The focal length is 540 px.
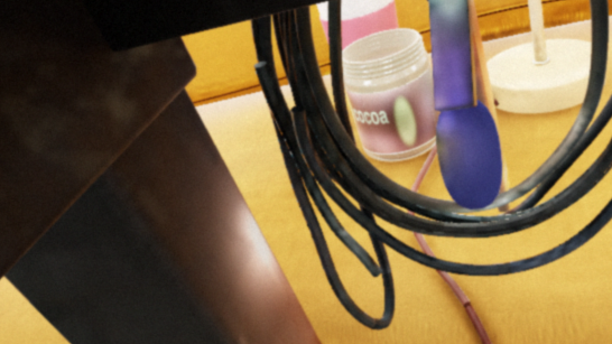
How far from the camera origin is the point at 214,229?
0.624ft

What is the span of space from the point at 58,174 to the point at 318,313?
311mm

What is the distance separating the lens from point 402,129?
1.639 feet

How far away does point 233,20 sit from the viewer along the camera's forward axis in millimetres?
132

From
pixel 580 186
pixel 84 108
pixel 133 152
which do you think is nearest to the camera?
pixel 84 108

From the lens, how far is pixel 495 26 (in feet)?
2.461

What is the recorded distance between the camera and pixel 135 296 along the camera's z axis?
0.186m

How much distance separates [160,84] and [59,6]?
1.40 inches

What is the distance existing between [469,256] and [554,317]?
0.252ft

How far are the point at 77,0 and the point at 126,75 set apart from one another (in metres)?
0.021

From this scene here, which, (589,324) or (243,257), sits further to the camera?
(589,324)

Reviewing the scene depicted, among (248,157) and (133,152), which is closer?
(133,152)

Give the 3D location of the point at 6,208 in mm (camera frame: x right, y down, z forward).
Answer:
(-63, 8, 118)

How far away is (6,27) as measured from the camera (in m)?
0.123

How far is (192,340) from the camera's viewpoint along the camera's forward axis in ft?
0.635

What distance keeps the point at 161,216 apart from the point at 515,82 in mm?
446

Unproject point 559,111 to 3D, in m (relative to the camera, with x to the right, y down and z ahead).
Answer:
(0.245, -0.059, 0.503)

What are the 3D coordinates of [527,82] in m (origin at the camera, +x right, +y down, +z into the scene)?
(0.217, -0.088, 0.514)

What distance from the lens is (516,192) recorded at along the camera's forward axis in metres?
0.227

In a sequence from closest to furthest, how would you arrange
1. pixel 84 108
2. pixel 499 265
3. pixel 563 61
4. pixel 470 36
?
pixel 84 108, pixel 470 36, pixel 499 265, pixel 563 61

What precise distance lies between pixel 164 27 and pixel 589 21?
708 mm

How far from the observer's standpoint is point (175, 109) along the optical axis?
17.9 centimetres

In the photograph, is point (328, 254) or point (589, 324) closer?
point (328, 254)
